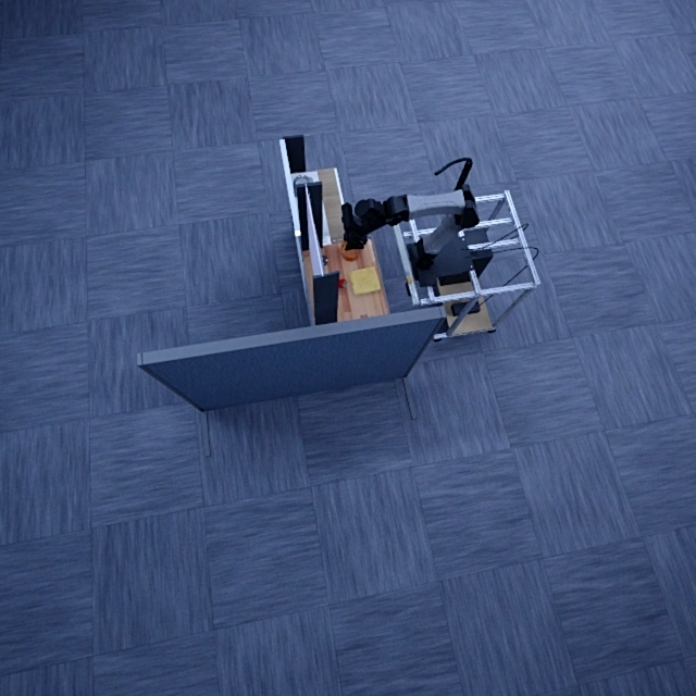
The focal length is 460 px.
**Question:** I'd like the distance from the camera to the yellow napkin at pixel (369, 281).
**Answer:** About 1.87 m.

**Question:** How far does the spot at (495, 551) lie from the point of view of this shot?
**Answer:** About 2.14 m.

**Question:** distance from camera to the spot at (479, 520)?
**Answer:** About 2.18 m.

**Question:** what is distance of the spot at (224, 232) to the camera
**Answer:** About 2.59 m.

